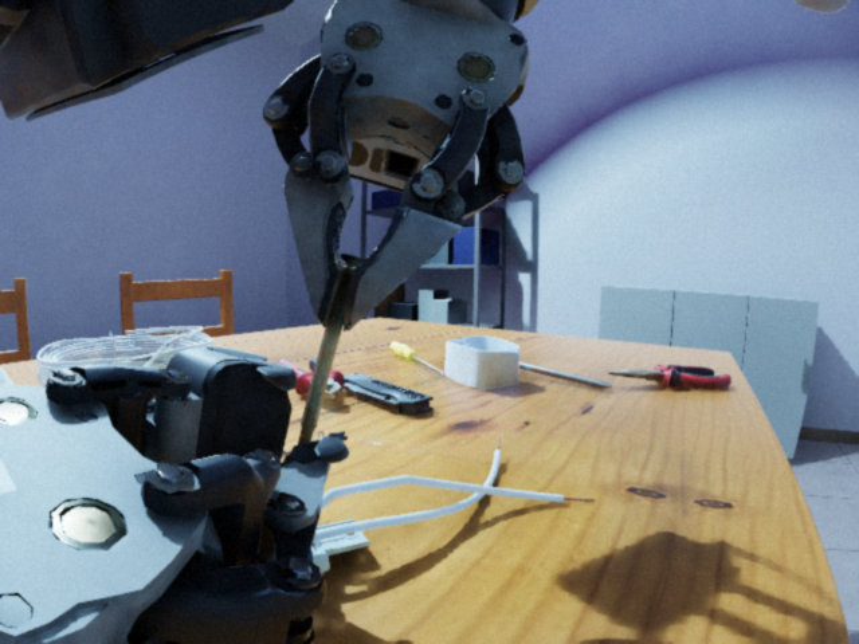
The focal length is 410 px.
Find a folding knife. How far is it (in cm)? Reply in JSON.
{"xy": [359, 387], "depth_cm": 41.0}
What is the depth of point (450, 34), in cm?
11.6
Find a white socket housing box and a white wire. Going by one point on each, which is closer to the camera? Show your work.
White socket housing box: at (477, 354), depth ≈ 43.2 cm
White wire: at (455, 509), depth ≈ 18.6 cm
Compare the depths: 18.6 < 43.2
Closer to the camera: white wire
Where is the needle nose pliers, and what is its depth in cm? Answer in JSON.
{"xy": [678, 376], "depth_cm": 41.8}
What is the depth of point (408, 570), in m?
0.153
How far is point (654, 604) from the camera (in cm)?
11.8
